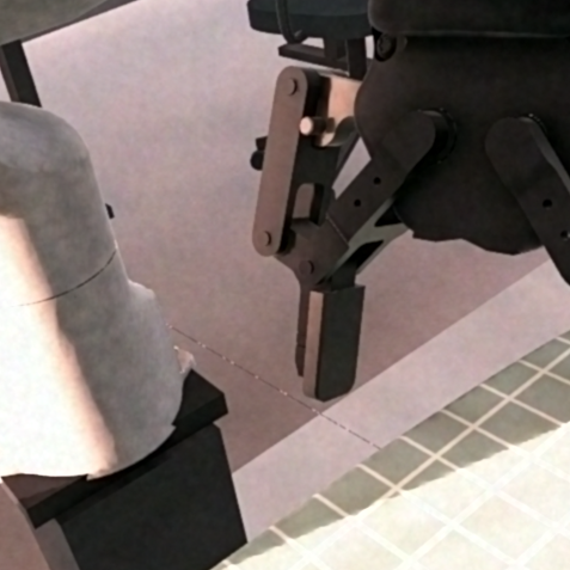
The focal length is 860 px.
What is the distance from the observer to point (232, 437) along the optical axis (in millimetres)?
1634

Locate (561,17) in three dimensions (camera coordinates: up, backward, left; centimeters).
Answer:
(5.9, -20.6, -6.1)

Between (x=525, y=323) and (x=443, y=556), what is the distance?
4.484 ft

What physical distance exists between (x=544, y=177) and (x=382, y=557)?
354 millimetres

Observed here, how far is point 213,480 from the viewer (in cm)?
66.1

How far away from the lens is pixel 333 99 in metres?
0.273

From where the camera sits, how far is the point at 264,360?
72.13 inches

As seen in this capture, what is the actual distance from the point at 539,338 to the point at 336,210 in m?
1.591

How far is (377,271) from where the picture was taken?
206.7 centimetres

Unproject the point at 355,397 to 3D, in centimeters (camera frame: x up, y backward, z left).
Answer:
(-22.4, -168.8, -13.8)

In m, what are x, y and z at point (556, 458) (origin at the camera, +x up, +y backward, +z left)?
(-0.116, -0.572, -0.180)

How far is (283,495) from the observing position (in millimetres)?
1486

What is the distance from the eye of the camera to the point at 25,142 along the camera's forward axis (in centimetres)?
50.2

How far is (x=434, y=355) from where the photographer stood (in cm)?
176.7

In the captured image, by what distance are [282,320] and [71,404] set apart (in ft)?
4.536

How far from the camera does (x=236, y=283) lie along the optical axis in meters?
2.112
